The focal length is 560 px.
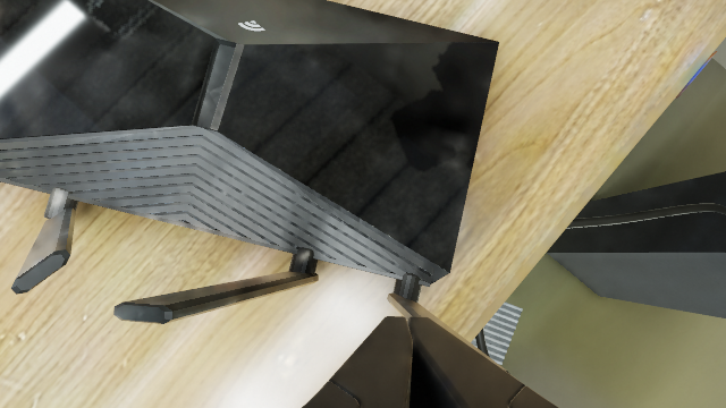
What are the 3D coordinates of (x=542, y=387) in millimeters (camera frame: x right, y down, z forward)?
(369, 376, 1146)

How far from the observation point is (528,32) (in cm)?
31.0

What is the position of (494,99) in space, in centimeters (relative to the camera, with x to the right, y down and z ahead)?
(7.2, -5.8, 30.7)

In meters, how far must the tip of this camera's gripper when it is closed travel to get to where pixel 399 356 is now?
0.026

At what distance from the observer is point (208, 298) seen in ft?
0.541

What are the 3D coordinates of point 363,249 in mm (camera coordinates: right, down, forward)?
(0, 22, 267)

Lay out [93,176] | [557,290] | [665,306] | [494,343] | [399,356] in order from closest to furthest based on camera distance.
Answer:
[399,356] < [93,176] < [494,343] < [665,306] < [557,290]

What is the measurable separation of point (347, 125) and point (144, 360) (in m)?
0.162

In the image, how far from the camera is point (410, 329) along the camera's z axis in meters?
0.101

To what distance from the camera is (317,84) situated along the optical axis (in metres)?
0.272

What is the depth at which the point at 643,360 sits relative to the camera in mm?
1153

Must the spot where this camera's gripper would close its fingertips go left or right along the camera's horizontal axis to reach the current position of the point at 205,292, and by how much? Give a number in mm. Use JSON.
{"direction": "left", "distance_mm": 57}

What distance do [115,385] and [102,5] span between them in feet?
0.637

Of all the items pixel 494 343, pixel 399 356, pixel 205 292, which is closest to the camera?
pixel 399 356

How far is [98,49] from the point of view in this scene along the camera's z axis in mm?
273

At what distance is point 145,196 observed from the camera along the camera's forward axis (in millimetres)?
270

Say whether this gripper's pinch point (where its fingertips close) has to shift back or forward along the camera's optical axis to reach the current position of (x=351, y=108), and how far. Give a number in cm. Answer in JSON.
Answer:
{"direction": "forward", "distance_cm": 16.3}

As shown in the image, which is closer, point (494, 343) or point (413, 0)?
point (413, 0)

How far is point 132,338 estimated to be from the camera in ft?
0.961

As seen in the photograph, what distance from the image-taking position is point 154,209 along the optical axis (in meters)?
0.269

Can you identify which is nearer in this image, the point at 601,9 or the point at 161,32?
the point at 161,32

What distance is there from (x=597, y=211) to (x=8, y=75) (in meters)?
1.023

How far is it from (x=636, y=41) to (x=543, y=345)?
0.952m

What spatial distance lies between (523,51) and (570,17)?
33 mm

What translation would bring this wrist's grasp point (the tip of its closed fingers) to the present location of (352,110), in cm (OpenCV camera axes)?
(-1.3, -7.3, 16.3)

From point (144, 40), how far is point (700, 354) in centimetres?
125.8
